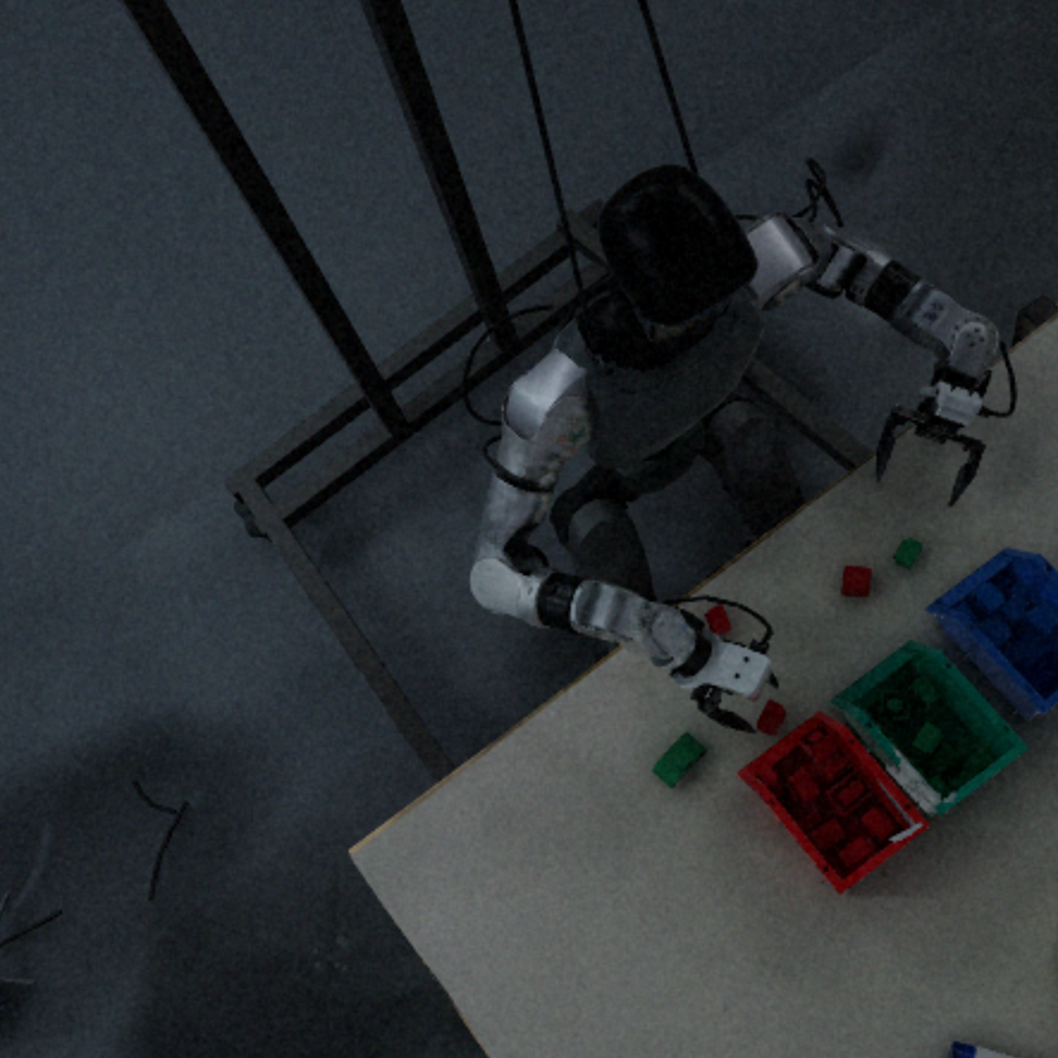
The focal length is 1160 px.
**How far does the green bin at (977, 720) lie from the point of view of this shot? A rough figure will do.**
About 4 ft.

